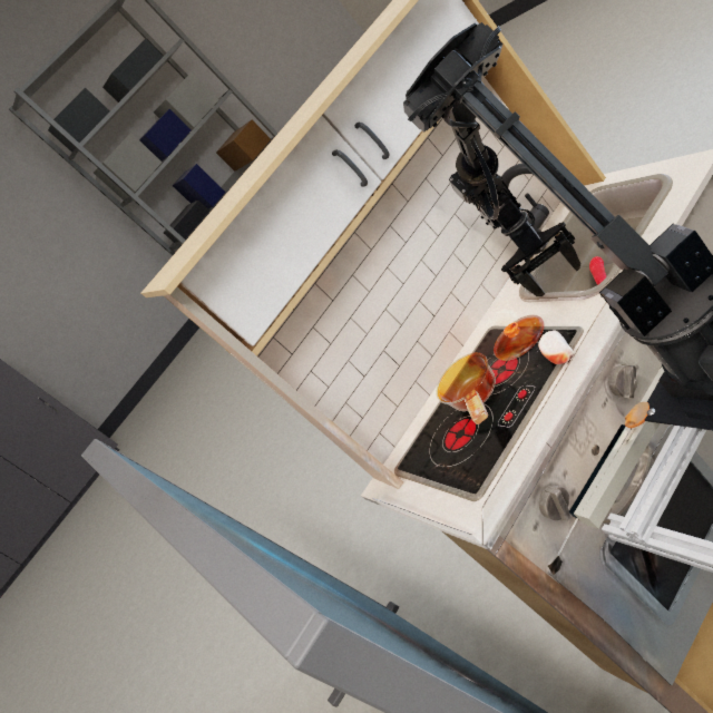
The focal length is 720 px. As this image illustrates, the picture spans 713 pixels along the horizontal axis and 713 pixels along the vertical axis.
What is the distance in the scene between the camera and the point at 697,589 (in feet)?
3.386

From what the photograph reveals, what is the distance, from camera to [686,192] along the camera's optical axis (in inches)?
39.56

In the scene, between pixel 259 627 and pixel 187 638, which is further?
pixel 187 638

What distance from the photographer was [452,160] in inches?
44.39

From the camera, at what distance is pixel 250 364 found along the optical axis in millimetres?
912

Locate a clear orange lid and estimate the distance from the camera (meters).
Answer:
[510,348], 1.029 meters

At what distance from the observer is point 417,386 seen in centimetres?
111.1

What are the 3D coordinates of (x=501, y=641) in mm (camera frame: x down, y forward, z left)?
(606, 1538, -310)

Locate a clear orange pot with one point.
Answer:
(457, 382)

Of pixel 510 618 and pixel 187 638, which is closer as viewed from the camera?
pixel 510 618

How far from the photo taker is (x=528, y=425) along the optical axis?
0.913 metres

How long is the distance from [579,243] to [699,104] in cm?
160.8

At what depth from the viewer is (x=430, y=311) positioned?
1118 mm

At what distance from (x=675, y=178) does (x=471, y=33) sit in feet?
1.721

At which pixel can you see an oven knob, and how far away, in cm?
(556, 510), 87.7 cm

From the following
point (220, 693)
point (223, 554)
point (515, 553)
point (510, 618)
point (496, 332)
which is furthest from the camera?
point (220, 693)

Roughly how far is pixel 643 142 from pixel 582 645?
1873 millimetres

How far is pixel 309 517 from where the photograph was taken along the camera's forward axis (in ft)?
7.928

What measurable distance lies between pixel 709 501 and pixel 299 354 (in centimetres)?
62.6

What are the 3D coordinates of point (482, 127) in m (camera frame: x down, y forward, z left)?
(-0.366, 1.154, -0.202)
